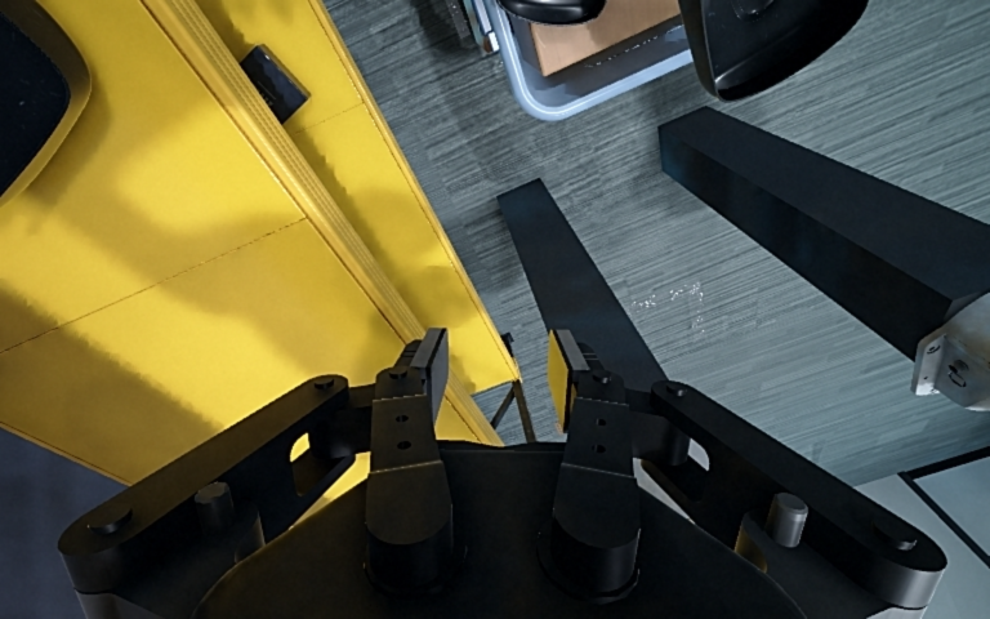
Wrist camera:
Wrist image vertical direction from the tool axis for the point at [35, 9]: Up
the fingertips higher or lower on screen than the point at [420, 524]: Higher
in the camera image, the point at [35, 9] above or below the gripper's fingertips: Above
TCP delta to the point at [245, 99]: Left by 21.0 centimetres, up by 12.7 centimetres, forward by 23.1 centimetres
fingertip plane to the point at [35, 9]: 16.7 centimetres
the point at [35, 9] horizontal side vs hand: Left
